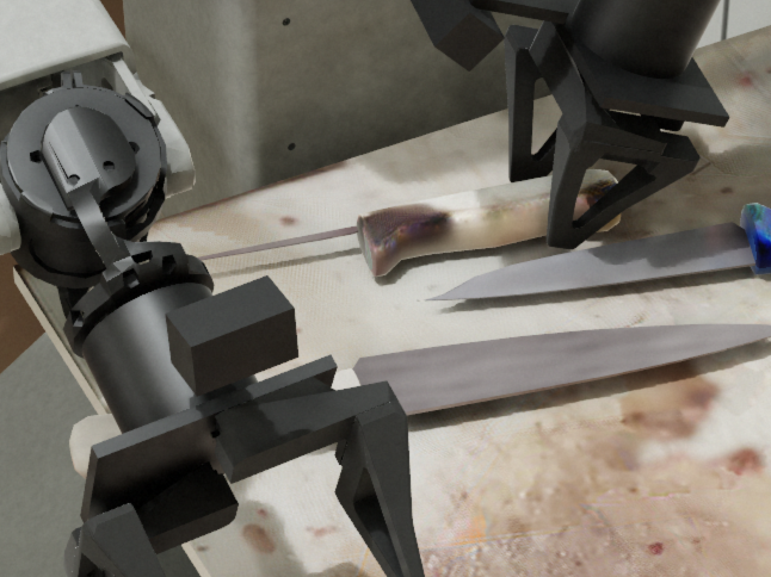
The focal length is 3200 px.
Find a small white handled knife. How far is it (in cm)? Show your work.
Pixel: (455, 217)
Opposite edges: (373, 211), (388, 271)
Size in the image = √((388 - 373)² + (271 - 211)²) = 62 px
True size ≈ 3.0 cm
Distance = focal length × true size / size in the image = 3200 × 3.0 / 62 = 154.8 cm
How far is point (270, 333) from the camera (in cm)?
117.0
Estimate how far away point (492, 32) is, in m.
1.402
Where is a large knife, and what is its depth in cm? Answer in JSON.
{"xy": [549, 368], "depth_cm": 142.0}
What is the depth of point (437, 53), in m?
1.587
